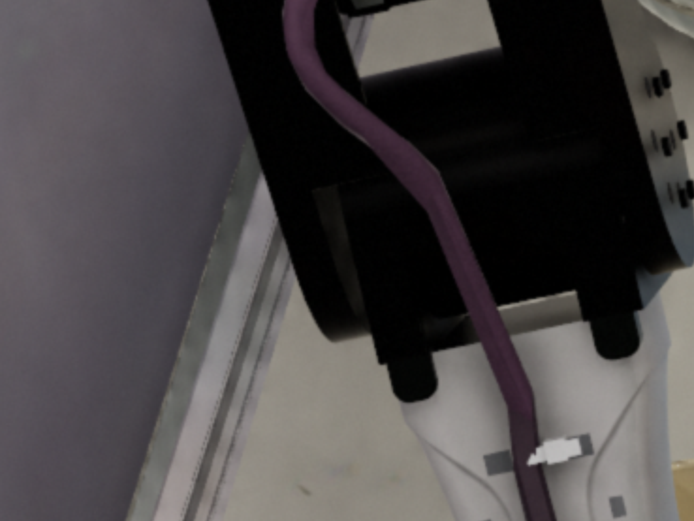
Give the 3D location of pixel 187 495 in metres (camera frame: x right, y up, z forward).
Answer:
(-0.049, -0.071, 1.535)

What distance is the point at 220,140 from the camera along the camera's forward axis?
5.241 feet

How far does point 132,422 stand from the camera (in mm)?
1568

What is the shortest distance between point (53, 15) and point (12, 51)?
0.03 m

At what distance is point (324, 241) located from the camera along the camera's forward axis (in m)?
1.21

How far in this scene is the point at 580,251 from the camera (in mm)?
1201

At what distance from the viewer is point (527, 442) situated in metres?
1.21

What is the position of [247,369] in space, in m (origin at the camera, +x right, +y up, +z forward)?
(-0.031, -0.034, 1.557)

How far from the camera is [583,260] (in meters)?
1.20

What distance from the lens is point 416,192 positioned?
117.0cm

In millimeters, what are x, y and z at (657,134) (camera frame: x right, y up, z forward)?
(75, 30, 1217)

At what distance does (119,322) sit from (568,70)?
38.5cm

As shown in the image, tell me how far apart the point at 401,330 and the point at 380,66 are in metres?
0.35

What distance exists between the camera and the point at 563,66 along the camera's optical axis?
3.888ft

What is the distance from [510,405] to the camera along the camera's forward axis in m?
1.20
